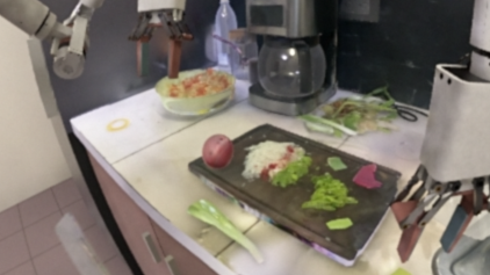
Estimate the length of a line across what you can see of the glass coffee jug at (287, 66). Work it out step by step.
True size ≈ 16.5 cm
Edges: (258, 66), (325, 66)
Size in pixels = 325 − 258 = 67 px
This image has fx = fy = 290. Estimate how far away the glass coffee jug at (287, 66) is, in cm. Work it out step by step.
Distance from the camera = focal length × true size ÷ size in pixels = 290 × 16.5 ÷ 67 = 71.4 cm
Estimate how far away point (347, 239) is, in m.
0.330
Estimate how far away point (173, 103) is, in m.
0.664
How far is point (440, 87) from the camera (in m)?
0.181
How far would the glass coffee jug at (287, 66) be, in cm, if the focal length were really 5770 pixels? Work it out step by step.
Distance from the camera = focal length × true size ÷ size in pixels = 5770 × 16.5 ÷ 67 = 1421.0 cm
